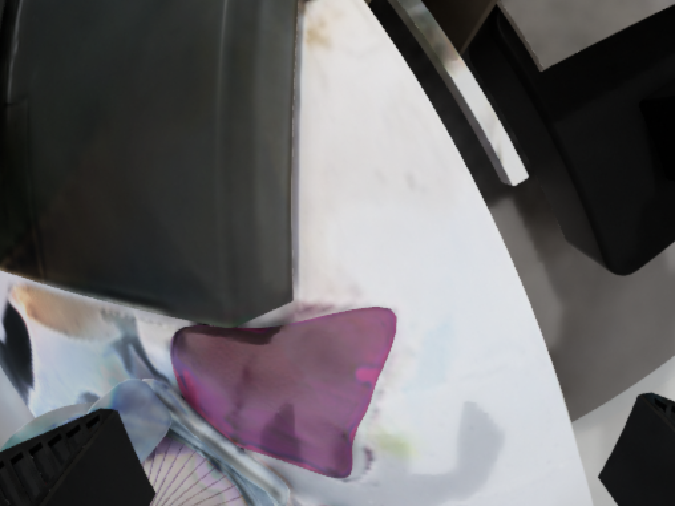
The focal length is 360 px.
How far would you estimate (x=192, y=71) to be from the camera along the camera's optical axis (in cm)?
13.2

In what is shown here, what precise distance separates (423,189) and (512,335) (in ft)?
0.352

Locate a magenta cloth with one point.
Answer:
[279,377]

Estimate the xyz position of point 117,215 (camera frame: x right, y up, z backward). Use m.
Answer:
(-0.113, 0.018, -0.159)

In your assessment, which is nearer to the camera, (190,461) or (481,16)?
(190,461)

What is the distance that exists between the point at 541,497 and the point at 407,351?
22.2cm

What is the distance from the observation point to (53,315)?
27.5cm

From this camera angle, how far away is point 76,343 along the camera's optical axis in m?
0.277

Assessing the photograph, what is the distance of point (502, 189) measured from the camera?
86.0cm

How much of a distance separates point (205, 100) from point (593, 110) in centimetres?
66.7

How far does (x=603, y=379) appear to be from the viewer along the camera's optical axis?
958 mm

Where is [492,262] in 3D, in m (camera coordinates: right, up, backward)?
(0.088, -0.006, -0.189)

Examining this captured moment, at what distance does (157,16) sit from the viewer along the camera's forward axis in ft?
0.418

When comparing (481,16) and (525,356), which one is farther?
(481,16)

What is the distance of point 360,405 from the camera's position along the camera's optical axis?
0.225m

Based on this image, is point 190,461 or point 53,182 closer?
point 53,182

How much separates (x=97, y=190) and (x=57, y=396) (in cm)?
34.1

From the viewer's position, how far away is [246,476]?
0.822 ft
